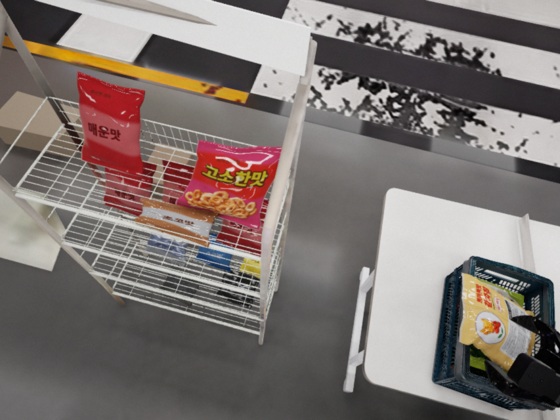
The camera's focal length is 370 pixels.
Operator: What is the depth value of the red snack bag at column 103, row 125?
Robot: The depth is 0.913 m.
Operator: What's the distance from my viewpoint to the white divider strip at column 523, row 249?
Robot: 1.126 m from the camera.
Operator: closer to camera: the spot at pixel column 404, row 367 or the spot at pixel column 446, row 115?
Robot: That's the spot at pixel column 404, row 367.
